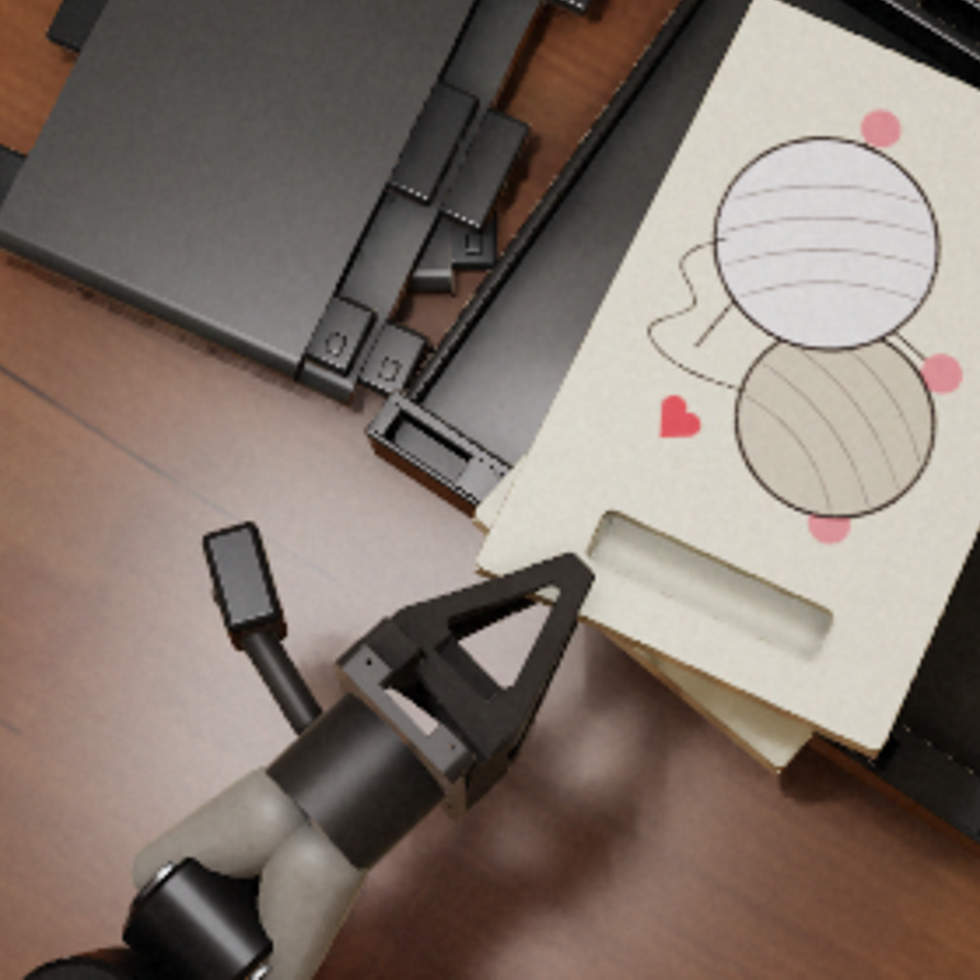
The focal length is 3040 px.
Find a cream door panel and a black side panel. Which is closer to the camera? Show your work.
Cream door panel: pixel (873, 229), depth ≈ 124.9 cm
Black side panel: pixel (155, 194), depth ≈ 139.5 cm
Depths: 124.9 < 139.5
Answer: cream door panel
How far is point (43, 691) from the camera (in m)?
1.40
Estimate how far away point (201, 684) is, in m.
1.40
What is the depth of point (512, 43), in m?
1.43
